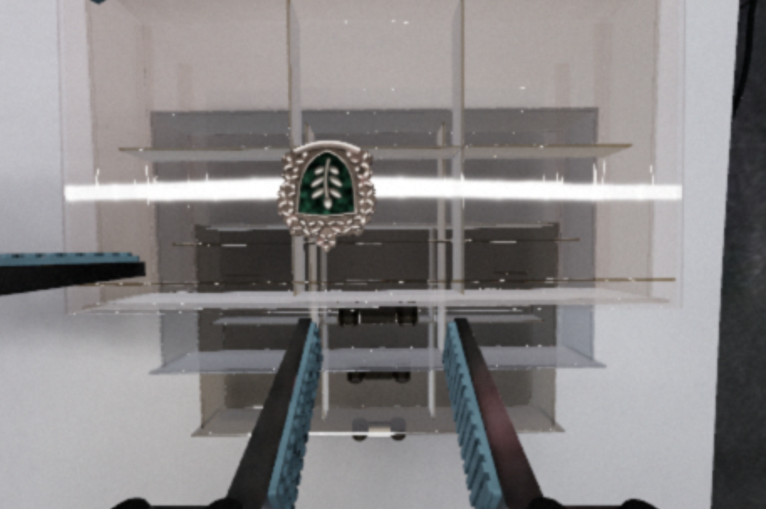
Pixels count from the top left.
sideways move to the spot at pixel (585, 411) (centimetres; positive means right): +14
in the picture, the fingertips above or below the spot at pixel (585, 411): above
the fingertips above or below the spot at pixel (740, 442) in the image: above
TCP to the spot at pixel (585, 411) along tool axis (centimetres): 4
